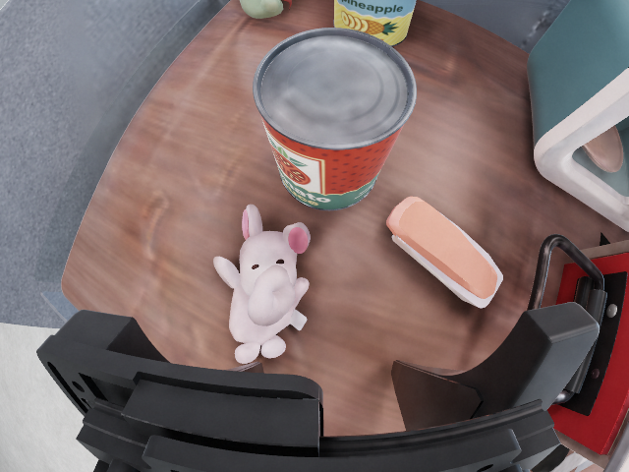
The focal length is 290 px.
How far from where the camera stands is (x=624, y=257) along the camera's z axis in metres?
0.10

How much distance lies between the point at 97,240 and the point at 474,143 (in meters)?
0.29

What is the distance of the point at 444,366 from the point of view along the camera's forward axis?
0.15m

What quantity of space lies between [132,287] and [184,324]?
4.8cm

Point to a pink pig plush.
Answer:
[277,298]

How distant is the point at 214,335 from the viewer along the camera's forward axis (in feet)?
0.53

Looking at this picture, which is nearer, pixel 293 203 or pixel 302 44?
pixel 302 44

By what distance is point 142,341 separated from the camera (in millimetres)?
52

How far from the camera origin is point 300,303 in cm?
16.2

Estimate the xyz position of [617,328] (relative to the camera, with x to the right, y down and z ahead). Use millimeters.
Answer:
(167, 51, 87)

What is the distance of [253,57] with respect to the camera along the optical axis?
0.638 ft

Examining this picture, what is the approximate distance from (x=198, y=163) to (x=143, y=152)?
0.05m

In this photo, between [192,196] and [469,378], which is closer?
[469,378]

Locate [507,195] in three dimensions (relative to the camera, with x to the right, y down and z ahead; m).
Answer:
(0.135, -0.029, 0.168)

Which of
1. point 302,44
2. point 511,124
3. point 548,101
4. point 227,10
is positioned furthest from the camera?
point 227,10

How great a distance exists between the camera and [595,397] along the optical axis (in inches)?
3.21

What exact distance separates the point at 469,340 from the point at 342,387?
0.276 ft

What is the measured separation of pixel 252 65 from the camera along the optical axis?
0.633 feet
